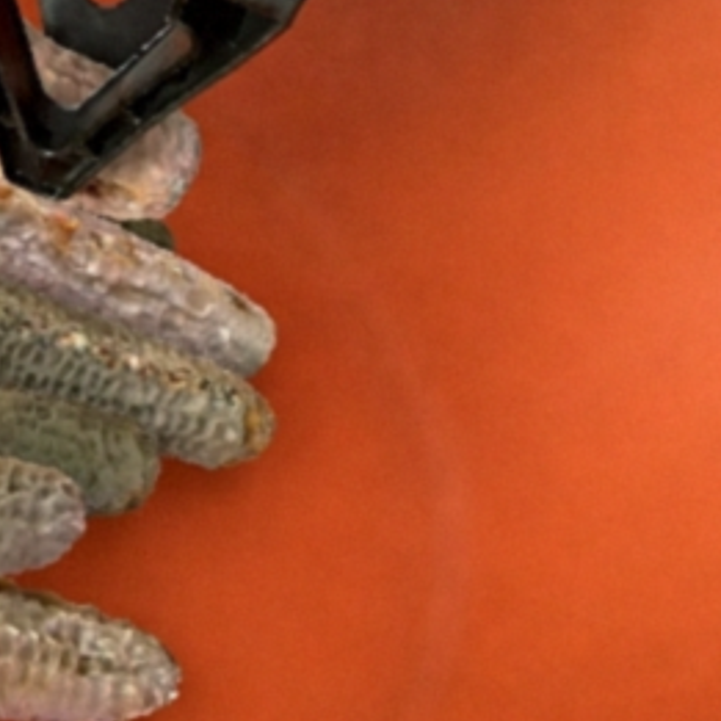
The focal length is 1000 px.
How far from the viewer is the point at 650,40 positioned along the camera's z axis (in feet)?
0.967

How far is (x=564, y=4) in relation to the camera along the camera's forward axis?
0.305 meters

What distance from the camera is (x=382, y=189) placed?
340mm

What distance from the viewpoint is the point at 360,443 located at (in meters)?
0.319

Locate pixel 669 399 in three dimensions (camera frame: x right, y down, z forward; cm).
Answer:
(7.7, 1.1, 27.5)

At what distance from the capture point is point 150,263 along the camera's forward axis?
0.883ft

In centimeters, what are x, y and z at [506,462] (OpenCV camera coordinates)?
(4.1, 3.1, 30.3)

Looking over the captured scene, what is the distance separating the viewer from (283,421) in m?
0.307

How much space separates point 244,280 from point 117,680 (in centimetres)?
15.6

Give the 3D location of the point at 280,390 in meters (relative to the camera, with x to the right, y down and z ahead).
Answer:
(-0.026, 0.010, 0.313)

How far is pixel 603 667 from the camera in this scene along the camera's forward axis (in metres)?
0.242

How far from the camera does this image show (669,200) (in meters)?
0.290

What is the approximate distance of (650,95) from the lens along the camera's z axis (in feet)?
0.968

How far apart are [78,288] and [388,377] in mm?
115
